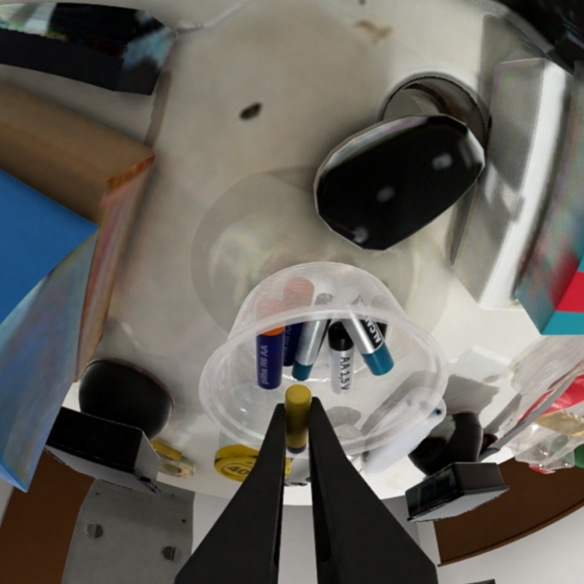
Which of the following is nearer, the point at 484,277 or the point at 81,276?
the point at 81,276

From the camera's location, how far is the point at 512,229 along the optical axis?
85 mm

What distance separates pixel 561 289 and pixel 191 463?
12.26 inches

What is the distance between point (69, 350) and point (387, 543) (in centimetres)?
12.0

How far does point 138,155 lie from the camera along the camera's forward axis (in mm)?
89

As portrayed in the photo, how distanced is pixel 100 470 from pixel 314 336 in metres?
0.14

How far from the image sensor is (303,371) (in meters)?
0.14

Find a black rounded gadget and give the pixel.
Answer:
(389,185)

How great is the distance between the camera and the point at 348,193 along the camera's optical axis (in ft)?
0.33

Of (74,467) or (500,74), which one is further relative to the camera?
(74,467)

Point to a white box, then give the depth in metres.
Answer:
[523,186], 0.076 metres

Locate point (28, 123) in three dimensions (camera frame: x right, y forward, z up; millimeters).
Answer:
(-87, 63, 57)

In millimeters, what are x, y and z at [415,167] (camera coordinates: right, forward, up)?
(43, 93, 43)

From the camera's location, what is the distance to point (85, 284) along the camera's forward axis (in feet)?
0.28

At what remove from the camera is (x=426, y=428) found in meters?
0.17

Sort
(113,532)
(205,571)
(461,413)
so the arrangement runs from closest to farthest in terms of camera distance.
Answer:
(205,571), (461,413), (113,532)

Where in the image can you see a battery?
(273, 340)

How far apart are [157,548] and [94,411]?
355mm

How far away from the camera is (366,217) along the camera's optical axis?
10.4cm

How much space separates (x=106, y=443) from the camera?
0.13 metres
